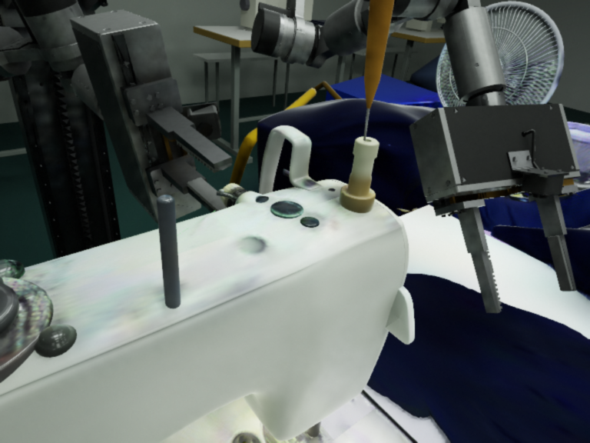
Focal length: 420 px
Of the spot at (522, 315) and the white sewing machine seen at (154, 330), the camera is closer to the white sewing machine seen at (154, 330).
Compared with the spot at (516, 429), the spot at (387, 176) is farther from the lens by 0.412 m.
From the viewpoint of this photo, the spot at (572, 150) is 0.416 m away.
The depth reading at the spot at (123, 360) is 0.144 m.
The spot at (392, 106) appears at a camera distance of 0.863 m.
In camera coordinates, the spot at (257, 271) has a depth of 0.179 m.
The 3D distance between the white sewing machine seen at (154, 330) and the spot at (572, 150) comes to 0.437 m.
